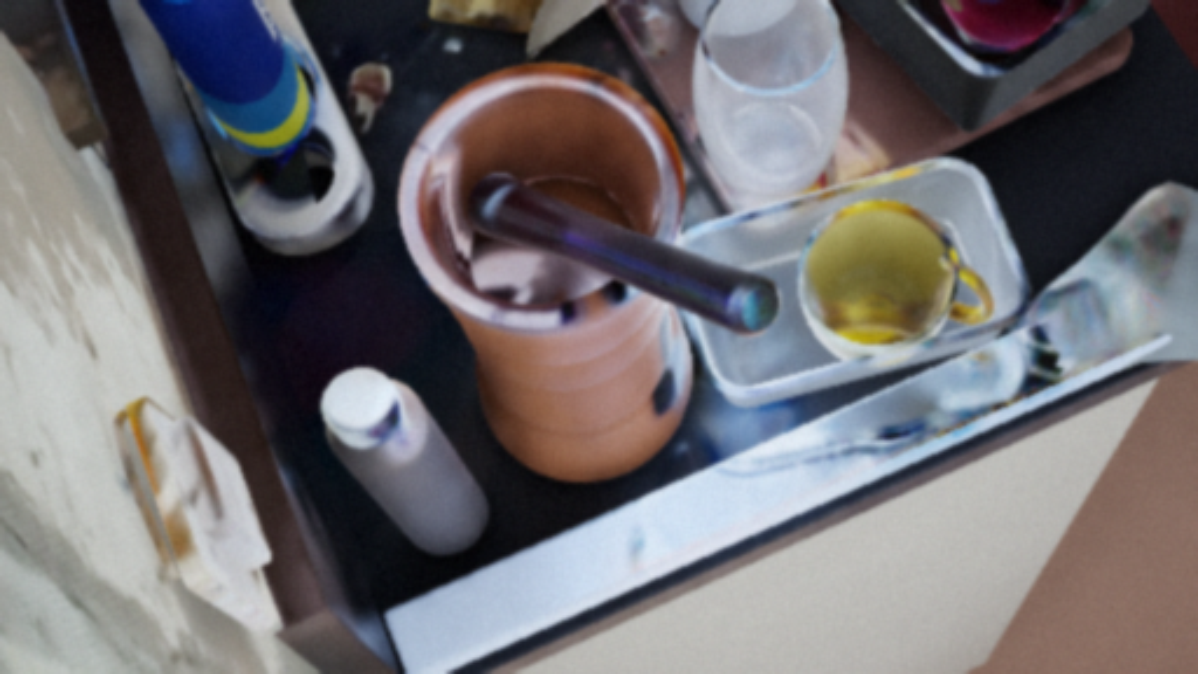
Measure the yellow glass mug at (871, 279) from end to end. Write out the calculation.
Real size ≈ 8.7 cm
Edges: (800, 304), (954, 251)
Size in pixels = √((954 − 800)² + (304 − 251)²) = 163 px
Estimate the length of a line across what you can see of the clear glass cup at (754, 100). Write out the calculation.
Real size ≈ 8.0 cm
Edges: (692, 100), (846, 100)
Size in pixels = 846 − 692 = 154 px
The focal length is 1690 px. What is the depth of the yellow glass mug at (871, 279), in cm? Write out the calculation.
Distance = focal length × real size / size in pixels = 1690 × 8.7 / 163 = 90.2 cm
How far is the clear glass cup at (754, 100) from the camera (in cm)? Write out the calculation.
Distance = focal length × real size / size in pixels = 1690 × 8.0 / 154 = 87.8 cm
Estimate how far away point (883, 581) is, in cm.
123.7
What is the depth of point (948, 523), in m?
1.157
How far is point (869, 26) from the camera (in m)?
0.980
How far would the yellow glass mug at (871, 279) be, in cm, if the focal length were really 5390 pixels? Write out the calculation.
Distance = focal length × real size / size in pixels = 5390 × 8.7 / 163 = 287.7 cm
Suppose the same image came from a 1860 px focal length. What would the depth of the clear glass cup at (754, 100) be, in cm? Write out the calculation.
Distance = focal length × real size / size in pixels = 1860 × 8.0 / 154 = 96.6 cm
